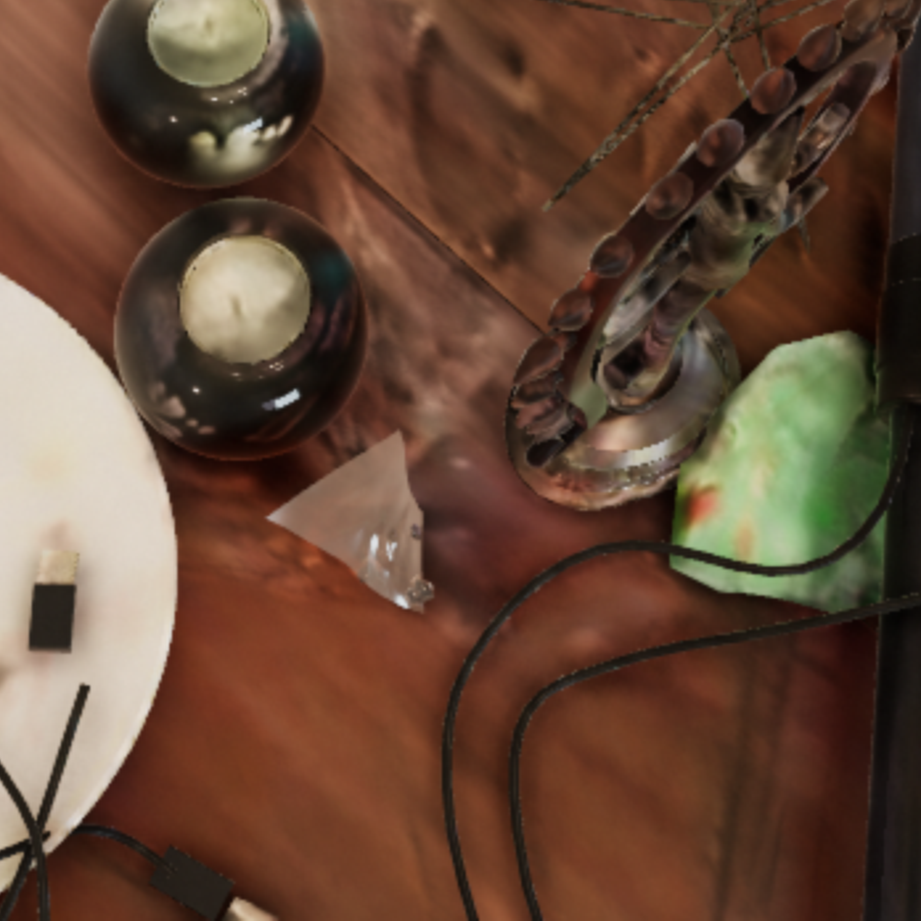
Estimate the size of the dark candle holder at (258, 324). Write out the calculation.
Actual size ≈ 7.9 cm
Edges: (242, 199), (242, 459)
Size in the image = 459 - 199 = 260 px
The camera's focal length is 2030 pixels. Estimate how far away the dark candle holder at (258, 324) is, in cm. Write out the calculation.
Distance = focal length * actual size / size in the image = 2030 * 7.9 / 260 = 61.7 cm
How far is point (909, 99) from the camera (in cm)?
66.2
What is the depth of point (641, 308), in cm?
51.7
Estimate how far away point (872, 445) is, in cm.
64.9
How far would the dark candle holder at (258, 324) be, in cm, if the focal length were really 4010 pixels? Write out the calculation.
Distance = focal length * actual size / size in the image = 4010 * 7.9 / 260 = 121.8 cm
